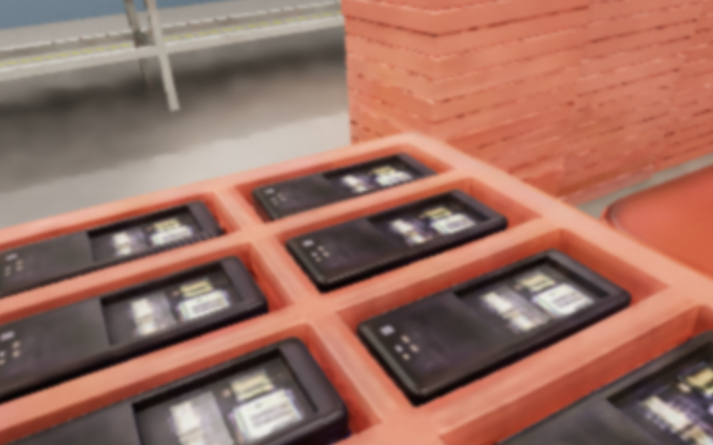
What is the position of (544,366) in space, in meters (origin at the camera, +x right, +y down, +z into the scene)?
(0.067, 0.052, 0.188)

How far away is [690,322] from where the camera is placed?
0.706ft

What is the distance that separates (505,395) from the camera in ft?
0.581

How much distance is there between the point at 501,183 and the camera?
31.2 centimetres

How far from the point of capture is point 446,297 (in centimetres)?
22.8

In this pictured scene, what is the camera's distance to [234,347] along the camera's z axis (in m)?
0.202

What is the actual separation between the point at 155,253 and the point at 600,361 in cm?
20.9

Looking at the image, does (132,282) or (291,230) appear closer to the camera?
(132,282)

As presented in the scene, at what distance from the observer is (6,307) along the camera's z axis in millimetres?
228

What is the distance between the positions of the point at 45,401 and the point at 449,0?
873 mm

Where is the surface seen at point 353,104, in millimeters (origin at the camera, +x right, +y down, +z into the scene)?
(-7, -258, 1209)

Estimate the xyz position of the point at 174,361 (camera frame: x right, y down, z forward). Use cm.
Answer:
(-6.8, 5.2, 19.5)

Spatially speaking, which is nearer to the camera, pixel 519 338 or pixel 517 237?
pixel 519 338

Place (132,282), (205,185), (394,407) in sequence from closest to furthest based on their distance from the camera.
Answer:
(394,407)
(132,282)
(205,185)

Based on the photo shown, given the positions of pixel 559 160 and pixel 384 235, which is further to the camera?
pixel 559 160

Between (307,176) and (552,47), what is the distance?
888mm

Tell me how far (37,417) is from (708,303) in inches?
9.94

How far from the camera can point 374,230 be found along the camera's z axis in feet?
0.910

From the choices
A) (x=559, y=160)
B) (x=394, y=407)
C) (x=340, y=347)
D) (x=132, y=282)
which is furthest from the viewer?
(x=559, y=160)

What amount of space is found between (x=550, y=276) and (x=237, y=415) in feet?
0.499

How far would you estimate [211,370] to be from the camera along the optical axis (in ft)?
0.633

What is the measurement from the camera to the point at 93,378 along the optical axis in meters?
0.189

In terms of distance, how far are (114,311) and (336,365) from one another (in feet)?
0.354
